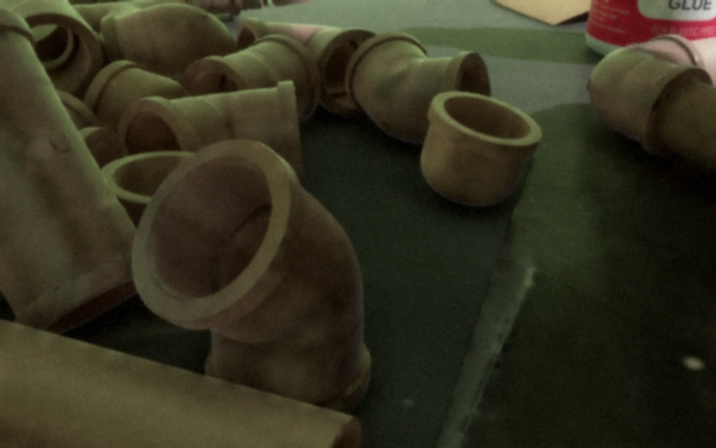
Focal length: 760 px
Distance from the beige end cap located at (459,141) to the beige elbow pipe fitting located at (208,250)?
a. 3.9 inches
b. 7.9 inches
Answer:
a.
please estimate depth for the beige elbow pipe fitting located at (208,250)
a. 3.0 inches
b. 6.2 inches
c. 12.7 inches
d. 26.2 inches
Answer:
b.
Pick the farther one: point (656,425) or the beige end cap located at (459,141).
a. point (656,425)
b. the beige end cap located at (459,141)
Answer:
b.
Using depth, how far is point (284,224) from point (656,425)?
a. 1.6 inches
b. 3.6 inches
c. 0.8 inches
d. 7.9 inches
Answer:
b.
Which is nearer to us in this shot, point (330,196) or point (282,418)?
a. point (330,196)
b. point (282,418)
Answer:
b.
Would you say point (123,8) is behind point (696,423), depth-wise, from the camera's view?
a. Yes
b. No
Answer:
a.
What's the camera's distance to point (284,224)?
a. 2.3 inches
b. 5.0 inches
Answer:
b.
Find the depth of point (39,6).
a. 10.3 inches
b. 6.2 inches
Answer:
a.
